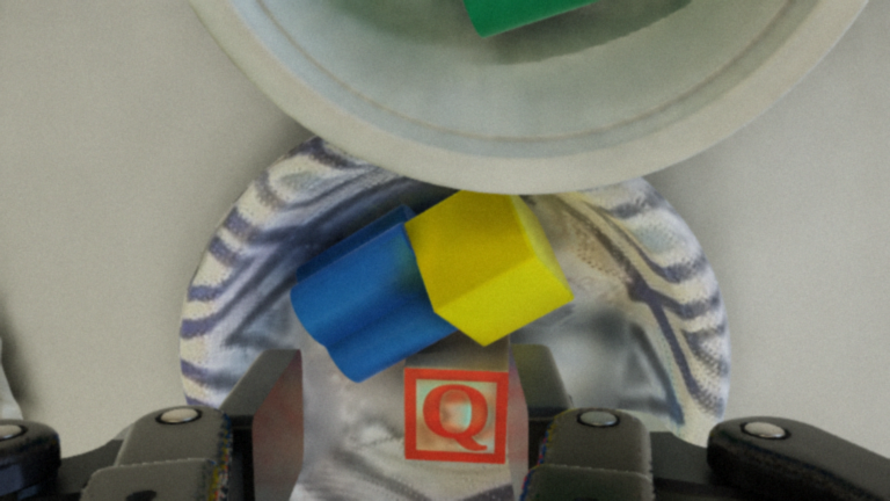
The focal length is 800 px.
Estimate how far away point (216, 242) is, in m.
0.207
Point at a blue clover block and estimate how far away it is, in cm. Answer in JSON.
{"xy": [366, 287], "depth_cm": 21.3}
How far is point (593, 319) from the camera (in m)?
0.246
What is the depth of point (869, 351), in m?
0.247
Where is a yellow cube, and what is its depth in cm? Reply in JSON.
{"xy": [482, 255], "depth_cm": 20.1}
